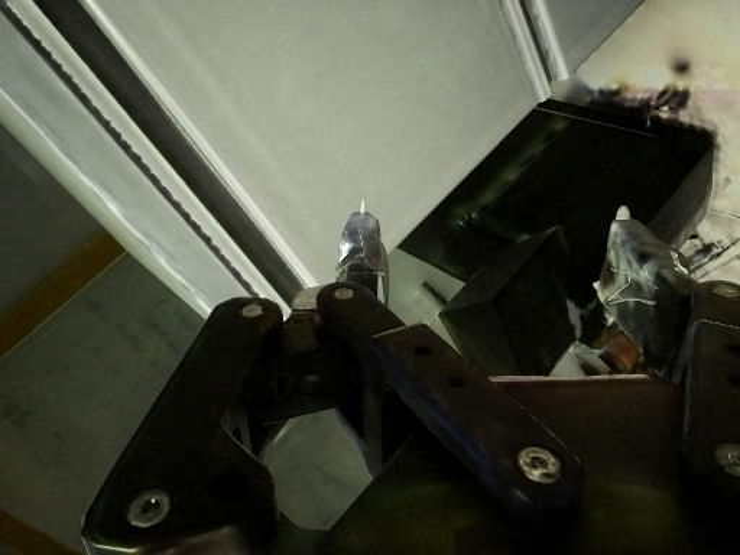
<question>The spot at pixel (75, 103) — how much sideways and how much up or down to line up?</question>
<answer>Left: 19.4cm, up: 0.9cm</answer>
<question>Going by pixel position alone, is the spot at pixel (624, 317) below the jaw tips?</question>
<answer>Yes</answer>
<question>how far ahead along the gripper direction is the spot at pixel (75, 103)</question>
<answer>About 16.7cm</answer>
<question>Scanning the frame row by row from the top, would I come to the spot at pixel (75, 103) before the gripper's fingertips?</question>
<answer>Yes</answer>
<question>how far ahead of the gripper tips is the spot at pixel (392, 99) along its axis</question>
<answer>About 28.4cm</answer>
